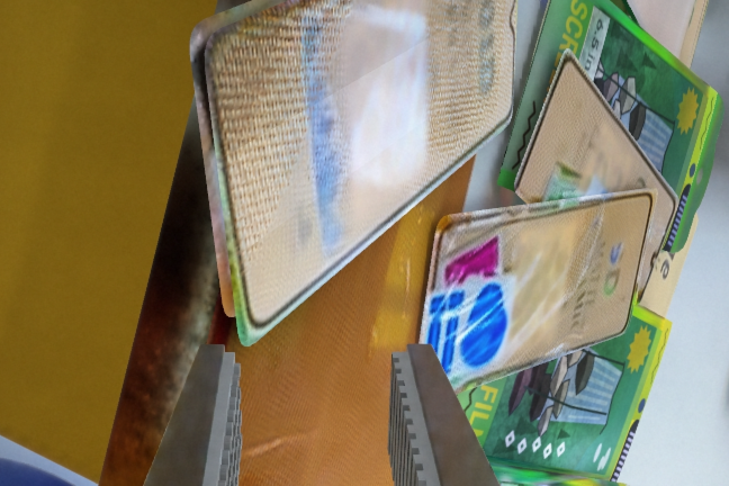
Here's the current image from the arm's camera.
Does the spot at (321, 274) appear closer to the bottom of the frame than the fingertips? No.
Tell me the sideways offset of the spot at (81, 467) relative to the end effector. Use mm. My estimate is 97 mm left.
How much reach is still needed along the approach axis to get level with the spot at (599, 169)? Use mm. About 226 mm, forward only.
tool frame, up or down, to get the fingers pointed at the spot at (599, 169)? It's down.
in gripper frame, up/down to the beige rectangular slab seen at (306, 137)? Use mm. That's 36 mm up, gripper frame.
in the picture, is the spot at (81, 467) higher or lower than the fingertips In the picture, the spot at (81, 467) appears lower than the fingertips.
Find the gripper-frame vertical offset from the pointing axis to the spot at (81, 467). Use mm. 138 mm down relative to the gripper axis.
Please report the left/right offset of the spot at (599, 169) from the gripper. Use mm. 129 mm right, roughly.
